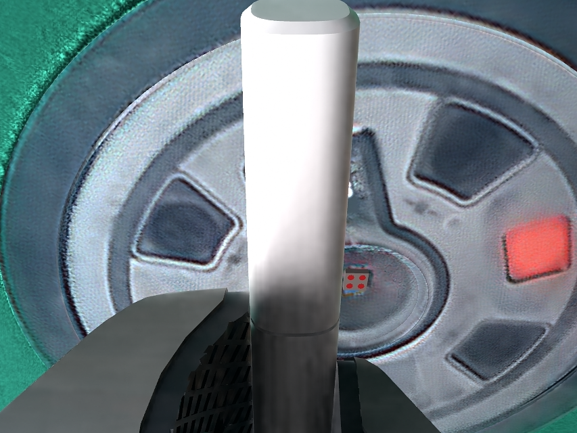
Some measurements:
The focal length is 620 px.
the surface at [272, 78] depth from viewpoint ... 6 centimeters
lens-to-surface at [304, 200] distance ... 7 centimeters
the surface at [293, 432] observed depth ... 9 centimeters
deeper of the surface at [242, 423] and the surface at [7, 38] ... the surface at [7, 38]
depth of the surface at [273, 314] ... 7 centimeters
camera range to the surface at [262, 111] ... 6 centimeters
